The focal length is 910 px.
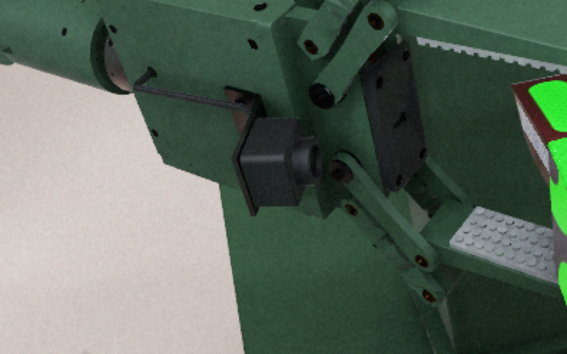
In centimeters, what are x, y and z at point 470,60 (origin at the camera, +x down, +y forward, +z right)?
(-8.2, 64.1, 13.3)

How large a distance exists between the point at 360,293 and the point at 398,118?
2.065ft

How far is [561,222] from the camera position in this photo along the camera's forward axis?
258mm

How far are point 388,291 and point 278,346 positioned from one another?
0.127 meters

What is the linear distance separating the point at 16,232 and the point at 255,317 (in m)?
0.890

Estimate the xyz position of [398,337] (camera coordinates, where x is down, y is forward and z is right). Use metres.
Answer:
(0.157, 0.886, 0.113)

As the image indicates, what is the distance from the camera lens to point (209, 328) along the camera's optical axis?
1396 millimetres

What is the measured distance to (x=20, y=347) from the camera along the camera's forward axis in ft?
4.794

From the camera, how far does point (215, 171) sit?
0.388 metres

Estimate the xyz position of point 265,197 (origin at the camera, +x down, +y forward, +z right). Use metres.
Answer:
(0.007, 0.317, -0.006)

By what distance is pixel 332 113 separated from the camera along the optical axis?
32.6 centimetres

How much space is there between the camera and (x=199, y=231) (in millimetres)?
1584

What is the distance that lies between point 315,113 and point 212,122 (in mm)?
52

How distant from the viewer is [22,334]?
1.484 metres

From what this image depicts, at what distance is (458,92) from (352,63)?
1.237ft

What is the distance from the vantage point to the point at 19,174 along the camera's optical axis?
6.106 feet

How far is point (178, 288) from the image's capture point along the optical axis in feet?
4.865
